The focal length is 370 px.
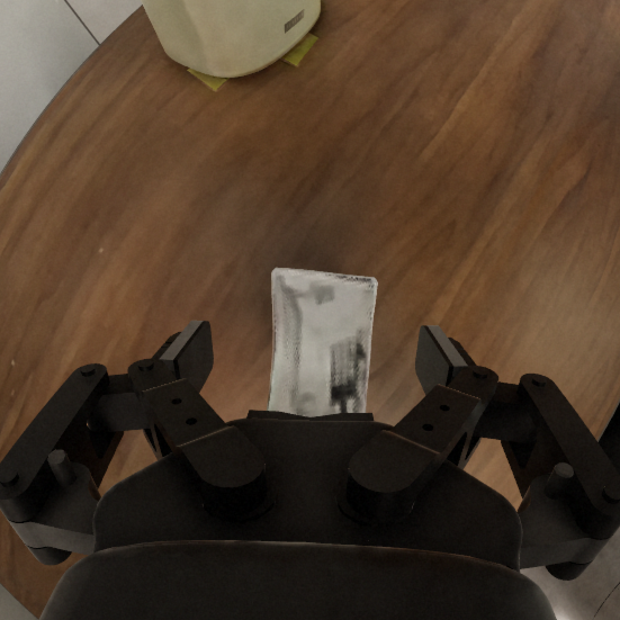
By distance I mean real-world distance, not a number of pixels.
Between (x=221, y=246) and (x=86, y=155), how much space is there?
154 mm

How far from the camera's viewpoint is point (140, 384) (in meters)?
0.094

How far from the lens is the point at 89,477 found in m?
0.068

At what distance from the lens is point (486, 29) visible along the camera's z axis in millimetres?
245

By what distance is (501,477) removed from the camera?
0.232 meters

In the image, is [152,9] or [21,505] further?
[152,9]

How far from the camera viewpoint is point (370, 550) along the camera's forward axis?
0.027m

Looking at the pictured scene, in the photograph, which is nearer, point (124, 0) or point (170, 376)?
point (170, 376)

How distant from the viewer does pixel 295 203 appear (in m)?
0.243

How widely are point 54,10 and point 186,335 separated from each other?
42.4 centimetres

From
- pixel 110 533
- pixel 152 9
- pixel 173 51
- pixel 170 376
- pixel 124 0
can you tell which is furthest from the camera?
pixel 124 0

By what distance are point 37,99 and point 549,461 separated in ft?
1.759

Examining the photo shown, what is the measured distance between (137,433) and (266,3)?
31.2cm

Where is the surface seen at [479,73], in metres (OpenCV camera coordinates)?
(0.144, -0.201, 0.244)

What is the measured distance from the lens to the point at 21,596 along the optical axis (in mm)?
237

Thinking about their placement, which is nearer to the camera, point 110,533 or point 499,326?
point 110,533

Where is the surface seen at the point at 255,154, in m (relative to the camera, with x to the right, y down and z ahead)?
(-0.039, -0.111, 0.245)

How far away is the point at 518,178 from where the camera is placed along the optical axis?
240 mm

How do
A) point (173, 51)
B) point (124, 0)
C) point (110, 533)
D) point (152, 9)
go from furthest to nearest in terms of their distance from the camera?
point (124, 0), point (173, 51), point (152, 9), point (110, 533)

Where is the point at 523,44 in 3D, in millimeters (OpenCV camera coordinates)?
(205, -254, 244)

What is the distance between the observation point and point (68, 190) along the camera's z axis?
0.815ft

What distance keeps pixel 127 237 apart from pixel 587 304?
14.21 inches

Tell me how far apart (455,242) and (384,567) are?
245 millimetres
